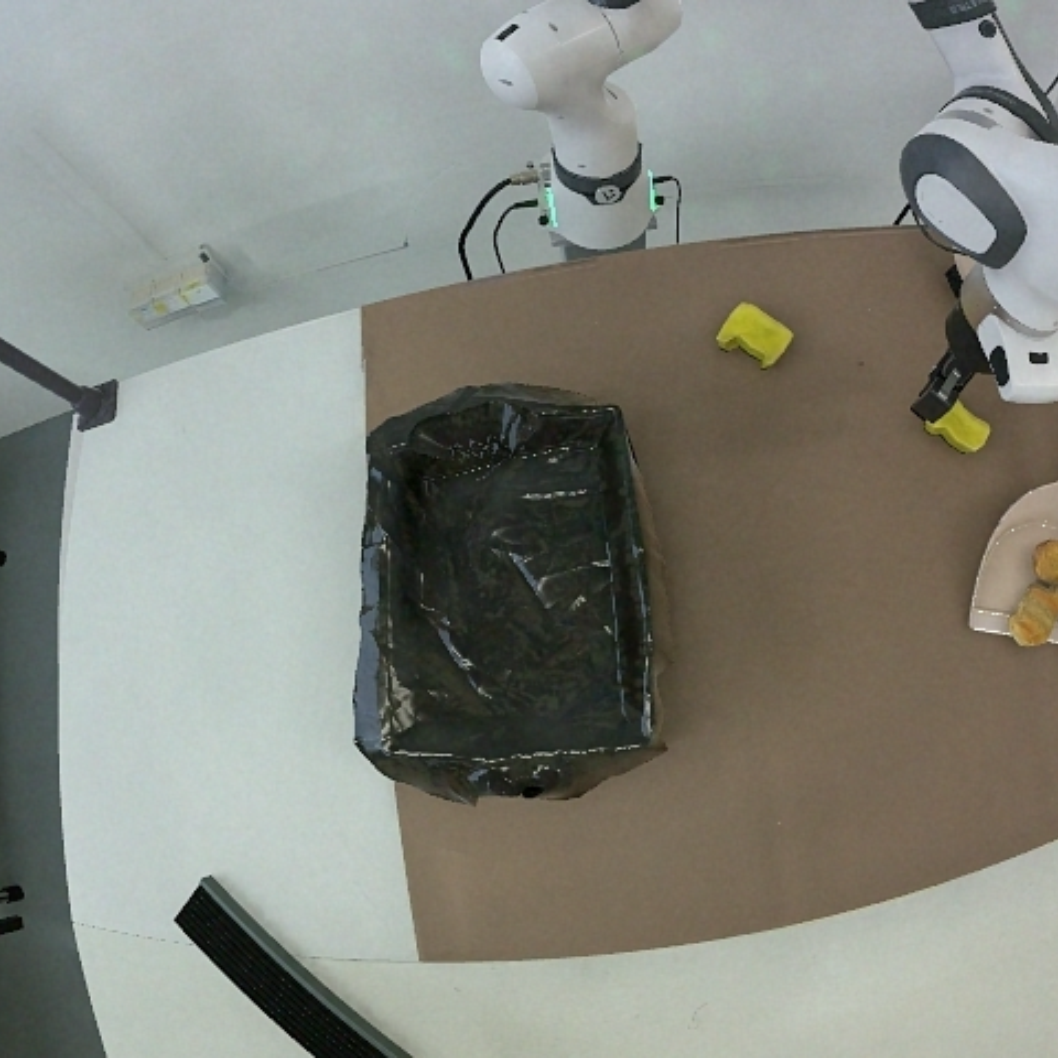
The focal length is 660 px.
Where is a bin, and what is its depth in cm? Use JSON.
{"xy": [494, 668], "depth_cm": 59.6}
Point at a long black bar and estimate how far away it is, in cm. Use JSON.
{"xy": [236, 933], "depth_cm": 62.8}
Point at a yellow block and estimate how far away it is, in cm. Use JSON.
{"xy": [752, 336], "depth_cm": 69.0}
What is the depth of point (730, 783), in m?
0.611
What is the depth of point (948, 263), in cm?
69.8
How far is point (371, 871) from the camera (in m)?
0.649
